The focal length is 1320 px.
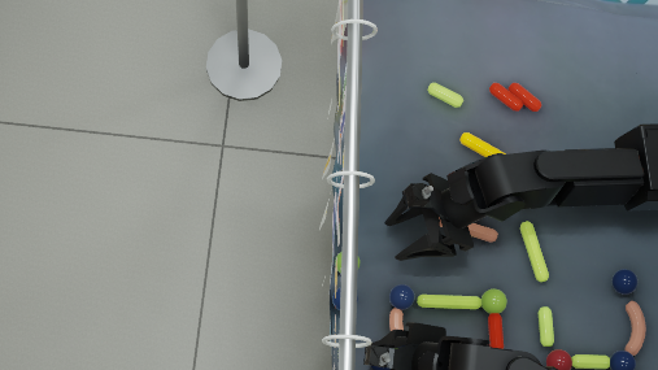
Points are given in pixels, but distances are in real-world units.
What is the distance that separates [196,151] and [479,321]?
1.006 meters

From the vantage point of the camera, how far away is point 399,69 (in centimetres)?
197.7

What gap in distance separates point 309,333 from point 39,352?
0.531 meters

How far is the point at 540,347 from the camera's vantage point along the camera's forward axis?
185.4cm

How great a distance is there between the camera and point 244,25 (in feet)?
8.390

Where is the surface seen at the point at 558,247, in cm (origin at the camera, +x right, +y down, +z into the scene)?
(32.8, 8.9, 190.2)

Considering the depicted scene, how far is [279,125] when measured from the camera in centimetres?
273.1

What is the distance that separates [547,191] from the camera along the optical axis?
68.81 inches

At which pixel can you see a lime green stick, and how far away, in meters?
(536, 266), 1.874 meters

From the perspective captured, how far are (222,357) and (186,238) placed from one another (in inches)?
10.03

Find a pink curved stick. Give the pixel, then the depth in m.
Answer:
(636, 325), 1.853 m

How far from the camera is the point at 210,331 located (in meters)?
2.589

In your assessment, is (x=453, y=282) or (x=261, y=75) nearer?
(x=453, y=282)

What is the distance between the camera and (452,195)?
1762mm

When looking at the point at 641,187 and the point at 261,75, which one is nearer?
the point at 641,187

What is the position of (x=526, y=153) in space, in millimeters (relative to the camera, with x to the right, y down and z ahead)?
(260, -41, 1759)

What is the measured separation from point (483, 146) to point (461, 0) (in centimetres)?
24.2

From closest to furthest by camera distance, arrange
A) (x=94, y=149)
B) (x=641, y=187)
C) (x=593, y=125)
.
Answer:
(x=641, y=187)
(x=593, y=125)
(x=94, y=149)

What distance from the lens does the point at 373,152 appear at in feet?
6.345
